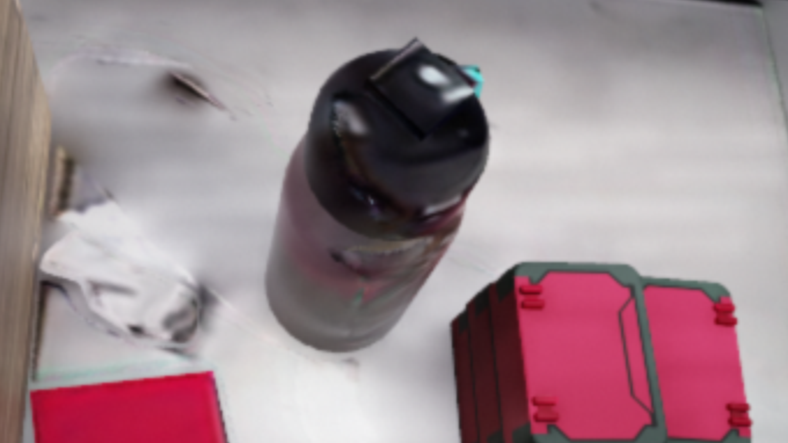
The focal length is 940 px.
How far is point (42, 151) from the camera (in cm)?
60.9
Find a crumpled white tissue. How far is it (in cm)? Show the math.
Pixel: (123, 291)
Endpoints: (46, 252), (196, 330)
Span in pixels = √((196 - 46)² + (330 - 252)²) = 169 px
Actual span ≈ 10.5 cm
Depth = focal length · actual span / span in pixels = 940 · 10.5 / 169 = 58.4 cm
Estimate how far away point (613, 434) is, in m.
0.466
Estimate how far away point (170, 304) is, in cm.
58.6
